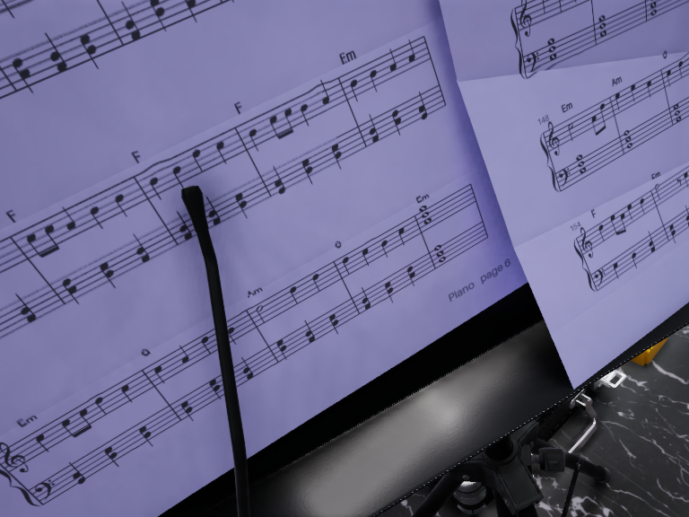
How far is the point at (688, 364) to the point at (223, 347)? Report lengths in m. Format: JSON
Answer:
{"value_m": 0.725}
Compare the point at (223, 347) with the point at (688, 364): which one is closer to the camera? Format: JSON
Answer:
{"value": "point at (223, 347)"}
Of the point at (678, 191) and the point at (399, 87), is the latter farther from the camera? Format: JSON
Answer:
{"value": false}
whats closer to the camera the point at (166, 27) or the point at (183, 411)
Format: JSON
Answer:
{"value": "point at (166, 27)"}
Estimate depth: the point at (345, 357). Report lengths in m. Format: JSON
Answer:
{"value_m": 0.186}
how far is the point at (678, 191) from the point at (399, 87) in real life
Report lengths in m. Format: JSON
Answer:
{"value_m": 0.129}
